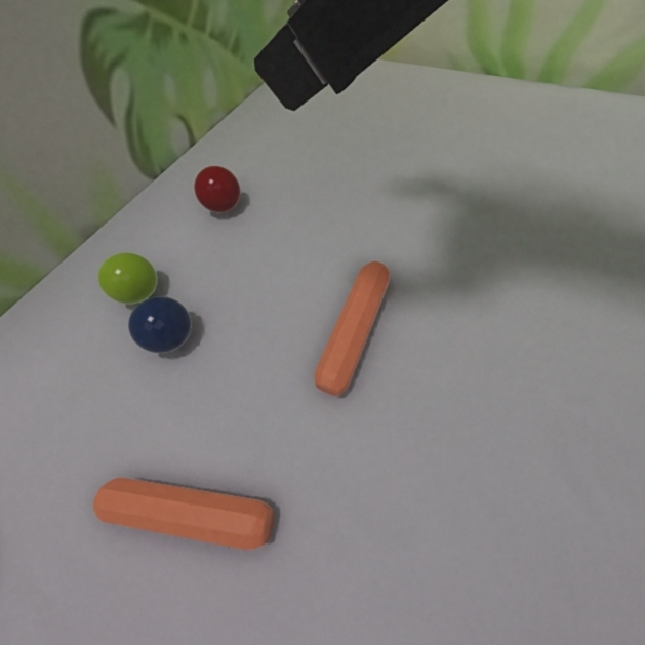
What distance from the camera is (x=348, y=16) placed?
0.09 metres

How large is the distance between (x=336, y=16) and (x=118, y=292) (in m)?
0.19

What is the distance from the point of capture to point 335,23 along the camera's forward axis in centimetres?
8.2

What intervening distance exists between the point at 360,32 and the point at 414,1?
0.051 feet

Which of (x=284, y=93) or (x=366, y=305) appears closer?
(x=284, y=93)

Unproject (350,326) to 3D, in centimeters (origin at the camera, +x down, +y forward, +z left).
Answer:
(0.3, 18.3, -1.5)

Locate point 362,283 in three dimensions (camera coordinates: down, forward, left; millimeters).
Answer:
(-22, 195, -23)

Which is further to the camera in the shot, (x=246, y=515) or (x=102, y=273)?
(x=102, y=273)

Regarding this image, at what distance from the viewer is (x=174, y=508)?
151mm

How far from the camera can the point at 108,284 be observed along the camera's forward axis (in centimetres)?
20.9

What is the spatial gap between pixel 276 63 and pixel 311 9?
27 mm

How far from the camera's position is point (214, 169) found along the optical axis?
0.24 m

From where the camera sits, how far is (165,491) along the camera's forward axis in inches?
6.21

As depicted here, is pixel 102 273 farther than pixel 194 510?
Yes

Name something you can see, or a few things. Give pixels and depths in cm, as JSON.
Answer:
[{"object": "red ball", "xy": [222, 195], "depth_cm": 24.5}, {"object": "blue ball", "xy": [151, 319], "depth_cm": 18.6}, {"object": "orange stick", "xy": [199, 511], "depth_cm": 14.9}, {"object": "green ball", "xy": [136, 286], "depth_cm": 21.4}]

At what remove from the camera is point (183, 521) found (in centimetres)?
14.8

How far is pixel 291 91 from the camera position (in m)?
0.10
